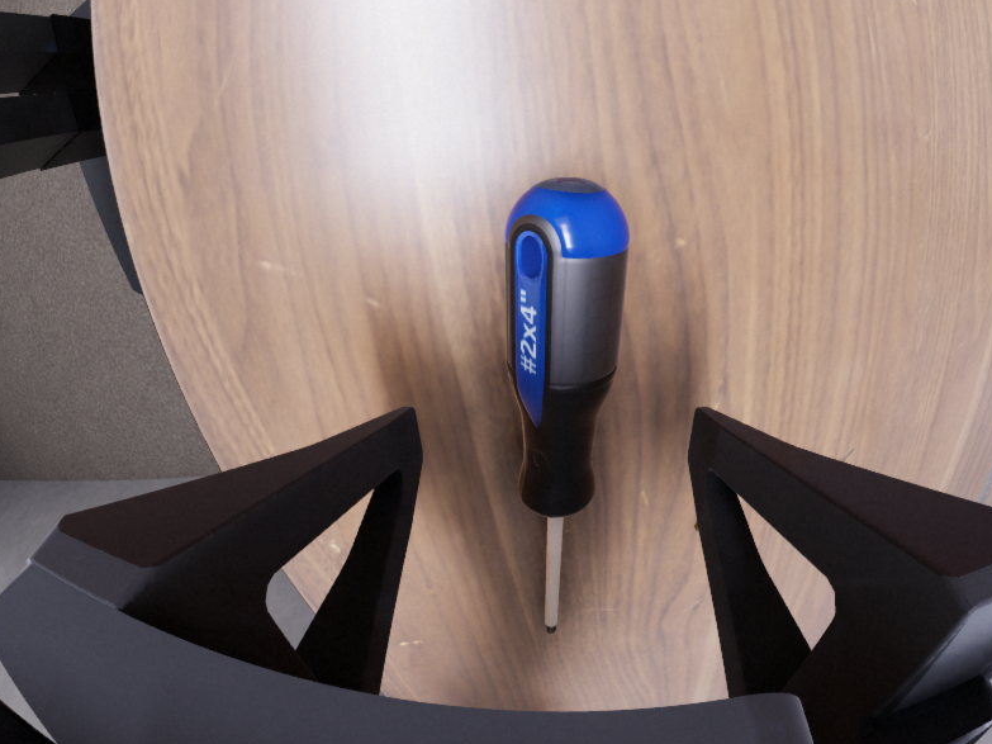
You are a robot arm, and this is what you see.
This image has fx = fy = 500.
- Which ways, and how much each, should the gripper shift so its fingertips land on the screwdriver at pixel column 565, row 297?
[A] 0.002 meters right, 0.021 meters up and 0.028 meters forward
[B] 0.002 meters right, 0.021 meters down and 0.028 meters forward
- [A]
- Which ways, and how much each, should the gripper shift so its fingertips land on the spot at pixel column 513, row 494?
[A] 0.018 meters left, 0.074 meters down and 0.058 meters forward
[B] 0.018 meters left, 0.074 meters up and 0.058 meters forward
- [A]
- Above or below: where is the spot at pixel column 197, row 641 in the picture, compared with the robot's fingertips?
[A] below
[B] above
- [A]
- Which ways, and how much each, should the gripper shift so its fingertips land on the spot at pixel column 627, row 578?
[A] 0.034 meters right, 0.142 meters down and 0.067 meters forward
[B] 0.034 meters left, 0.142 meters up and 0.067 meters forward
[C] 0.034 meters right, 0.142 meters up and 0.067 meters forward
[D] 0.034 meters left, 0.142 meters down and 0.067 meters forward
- [A]
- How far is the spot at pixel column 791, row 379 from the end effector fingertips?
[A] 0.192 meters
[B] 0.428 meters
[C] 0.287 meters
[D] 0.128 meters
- [D]
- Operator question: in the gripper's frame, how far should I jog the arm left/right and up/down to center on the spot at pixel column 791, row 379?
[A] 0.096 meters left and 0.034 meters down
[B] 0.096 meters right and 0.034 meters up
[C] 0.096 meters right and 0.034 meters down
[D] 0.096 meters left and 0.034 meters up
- [C]
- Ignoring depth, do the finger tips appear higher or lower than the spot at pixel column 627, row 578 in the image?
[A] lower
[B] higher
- [B]
